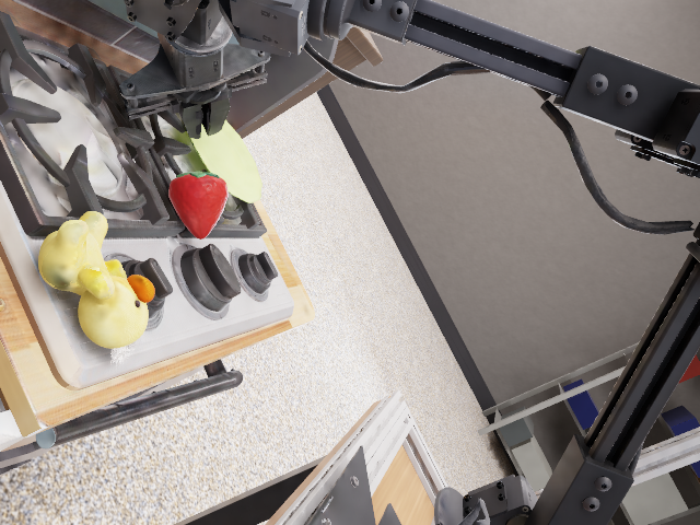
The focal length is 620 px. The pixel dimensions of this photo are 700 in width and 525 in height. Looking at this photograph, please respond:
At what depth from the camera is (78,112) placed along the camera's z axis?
385 millimetres

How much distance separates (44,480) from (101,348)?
71.2cm

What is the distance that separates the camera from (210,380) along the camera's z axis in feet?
1.635

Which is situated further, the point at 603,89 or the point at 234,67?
the point at 234,67

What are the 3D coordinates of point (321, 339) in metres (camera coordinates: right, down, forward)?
(-0.099, 0.263, 2.107)

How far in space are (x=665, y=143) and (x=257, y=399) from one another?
54.24 inches

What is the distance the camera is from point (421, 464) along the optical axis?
682mm

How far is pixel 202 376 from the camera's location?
1.372 metres

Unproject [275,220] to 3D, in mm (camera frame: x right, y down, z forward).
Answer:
(-276, -155, 2272)

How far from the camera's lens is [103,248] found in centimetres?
35.2

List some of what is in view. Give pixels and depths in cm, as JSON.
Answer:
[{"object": "stove knob", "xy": [219, 284], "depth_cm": 42.0}, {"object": "yellow stuffed duck", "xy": [76, 258], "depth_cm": 28.1}, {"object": "red strawberry", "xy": [207, 190], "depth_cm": 41.1}]

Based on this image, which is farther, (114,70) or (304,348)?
(304,348)

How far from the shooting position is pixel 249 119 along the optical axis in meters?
0.594

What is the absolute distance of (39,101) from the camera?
35.5 cm

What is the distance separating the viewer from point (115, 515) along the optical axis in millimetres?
972

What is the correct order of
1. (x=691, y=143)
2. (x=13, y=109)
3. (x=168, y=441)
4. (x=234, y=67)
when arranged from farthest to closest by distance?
(x=168, y=441)
(x=234, y=67)
(x=13, y=109)
(x=691, y=143)

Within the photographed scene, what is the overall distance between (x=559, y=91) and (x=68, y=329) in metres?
0.260

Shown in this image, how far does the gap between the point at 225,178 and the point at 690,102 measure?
34.5cm
